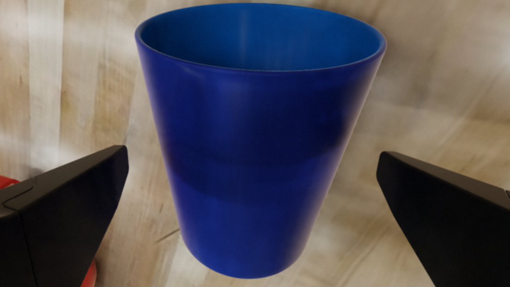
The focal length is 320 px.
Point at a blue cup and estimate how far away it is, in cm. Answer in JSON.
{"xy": [296, 76], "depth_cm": 7.5}
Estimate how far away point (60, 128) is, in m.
0.223
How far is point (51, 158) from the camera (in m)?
0.238
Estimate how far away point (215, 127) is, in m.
0.087
